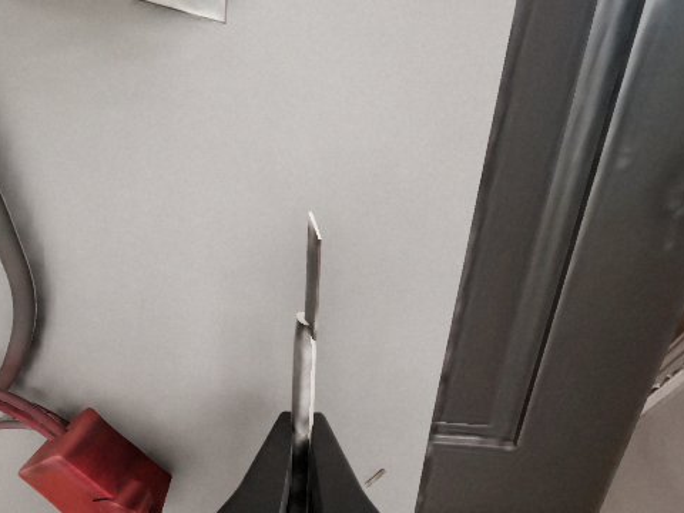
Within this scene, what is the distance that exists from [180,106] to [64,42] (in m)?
0.03

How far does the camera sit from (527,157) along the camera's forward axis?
134mm

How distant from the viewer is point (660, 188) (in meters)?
0.14

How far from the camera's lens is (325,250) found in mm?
125

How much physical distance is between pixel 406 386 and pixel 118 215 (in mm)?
111

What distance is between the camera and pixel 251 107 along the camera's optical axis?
0.357 feet

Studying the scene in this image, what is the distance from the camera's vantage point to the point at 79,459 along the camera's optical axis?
4.93 inches

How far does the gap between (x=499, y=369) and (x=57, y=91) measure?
0.18 m

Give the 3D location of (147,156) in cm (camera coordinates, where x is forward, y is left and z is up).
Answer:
(11.2, 5.6, 2.9)

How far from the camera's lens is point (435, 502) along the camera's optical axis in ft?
0.62

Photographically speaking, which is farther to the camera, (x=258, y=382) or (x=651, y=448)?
(x=651, y=448)

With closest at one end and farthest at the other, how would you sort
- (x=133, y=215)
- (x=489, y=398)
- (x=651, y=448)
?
(x=133, y=215)
(x=489, y=398)
(x=651, y=448)

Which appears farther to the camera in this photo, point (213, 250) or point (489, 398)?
point (489, 398)

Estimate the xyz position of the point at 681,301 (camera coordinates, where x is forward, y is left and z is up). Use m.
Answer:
(0.155, -0.119, -0.016)

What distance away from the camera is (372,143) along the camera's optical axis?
0.374 feet

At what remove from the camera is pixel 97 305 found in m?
0.13

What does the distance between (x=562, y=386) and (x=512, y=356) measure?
23 mm
